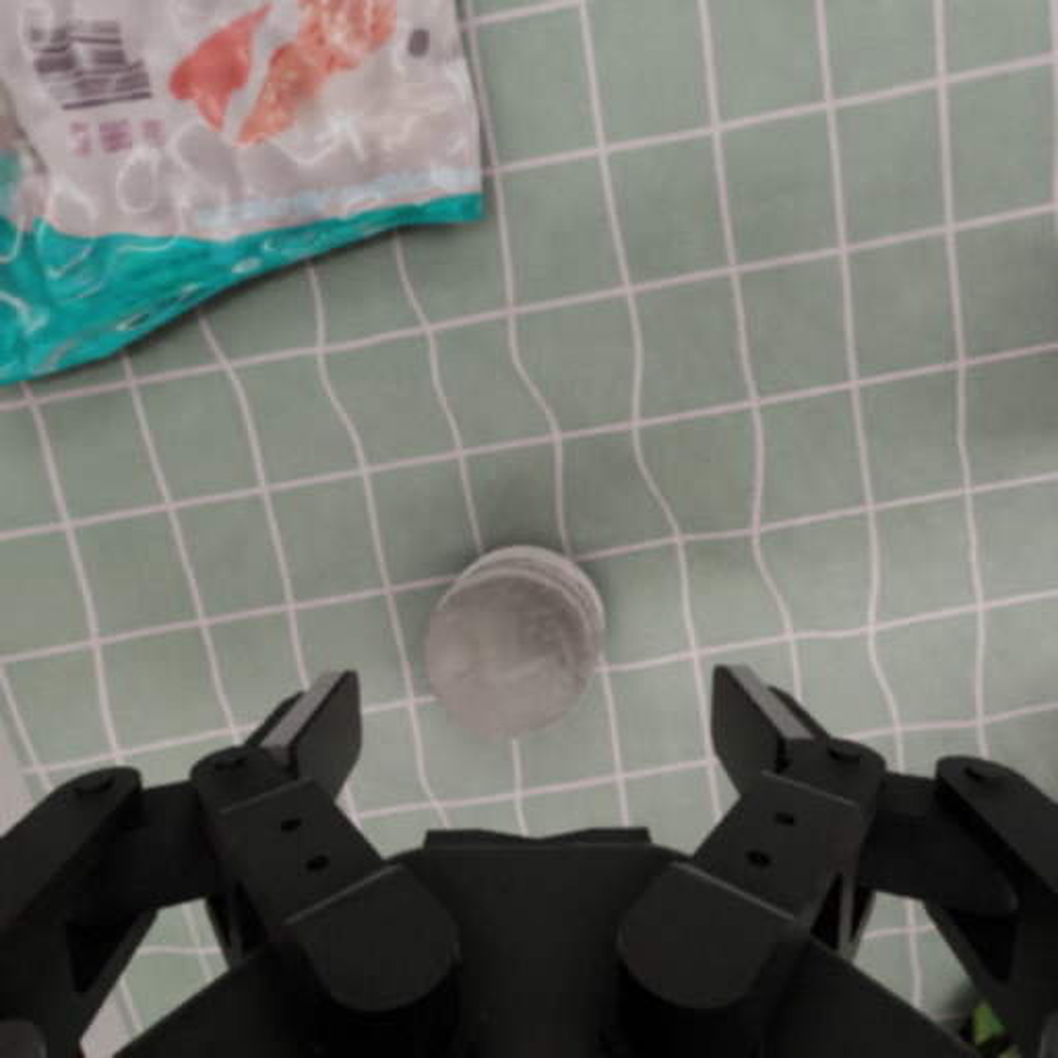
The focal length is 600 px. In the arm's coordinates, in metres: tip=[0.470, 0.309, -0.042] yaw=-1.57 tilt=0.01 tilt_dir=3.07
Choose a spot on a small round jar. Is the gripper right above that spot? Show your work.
Small round jar: pixel (523, 554)
Going straight down, the gripper lands at: (534, 621)
Gap right in the picture ≈ -0.004 m
Gap up in the picture ≈ 0.020 m
Picture right, in the arm's axes = (cos(yaw), sin(yaw)) = (cos(-1.57), sin(-1.57)) = (0.001, -1.000)
Picture up, in the arm's axes = (-sin(yaw), cos(yaw)) = (1.000, 0.001)
Move = gap right × picture right + gap up × picture up = -0.004 × (0.001, -1.000) + 0.020 × (1.000, 0.001) = (0.020, 0.004) m
Goal = tip + move = (0.470, 0.309) + (0.020, 0.004) = (0.490, 0.313) m
Distance to move = √(0.020² + 0.004²) = 0.02040 m
Lined up (within 0.02 m)? 0.02040 ≥ 0.02, so no
